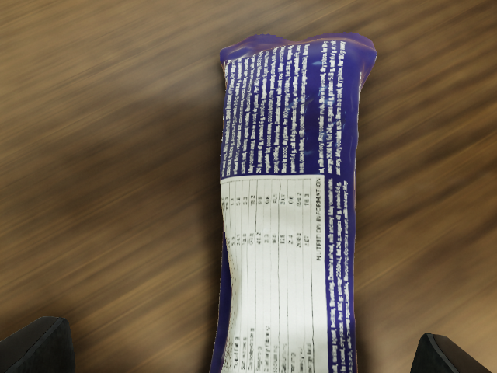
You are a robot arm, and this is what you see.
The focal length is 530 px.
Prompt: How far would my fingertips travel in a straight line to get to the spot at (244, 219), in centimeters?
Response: Close to 2.5 cm.

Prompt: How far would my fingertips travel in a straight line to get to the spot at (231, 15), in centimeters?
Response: Close to 9.4 cm.

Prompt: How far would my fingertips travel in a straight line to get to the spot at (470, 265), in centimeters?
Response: Close to 5.8 cm.

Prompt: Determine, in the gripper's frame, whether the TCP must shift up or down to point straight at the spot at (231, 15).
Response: Shift up.

